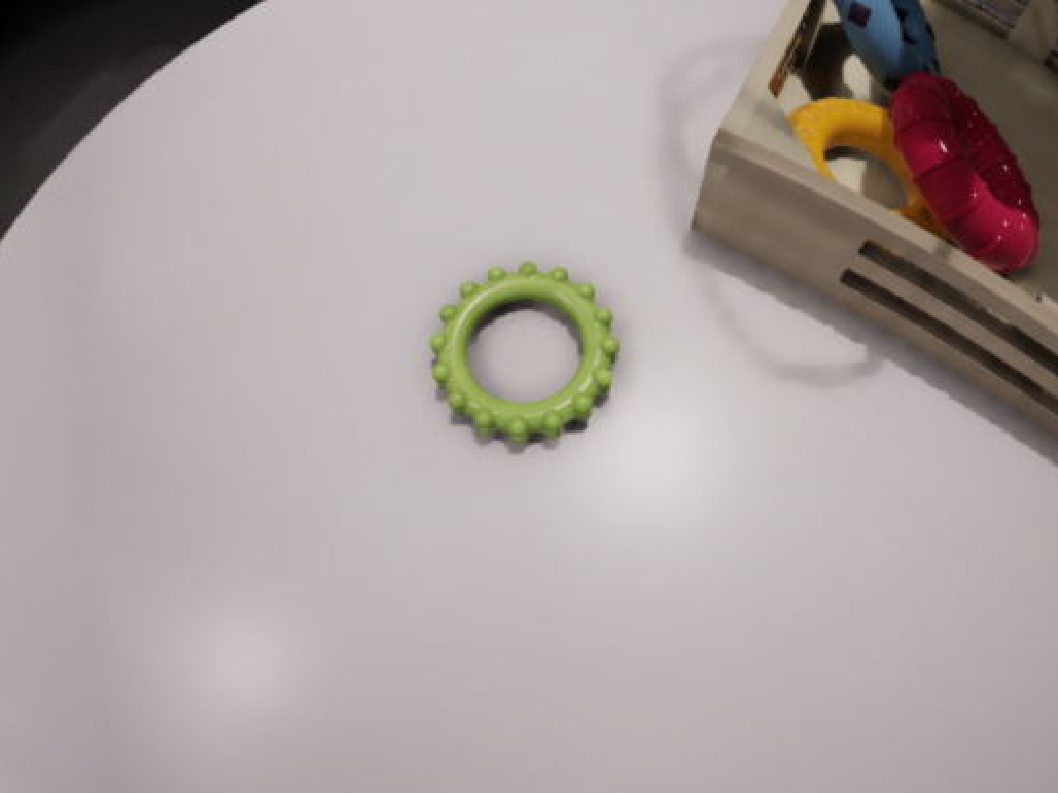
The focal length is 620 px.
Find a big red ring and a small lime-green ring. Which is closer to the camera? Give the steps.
Big red ring: pixel (935, 153), depth ≈ 18.2 cm
Small lime-green ring: pixel (569, 299), depth ≈ 22.2 cm
Compare the depths: 18.2 < 22.2
Closer to the camera: big red ring
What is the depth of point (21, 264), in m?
0.286
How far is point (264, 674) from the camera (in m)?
0.196
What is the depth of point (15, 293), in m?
0.278
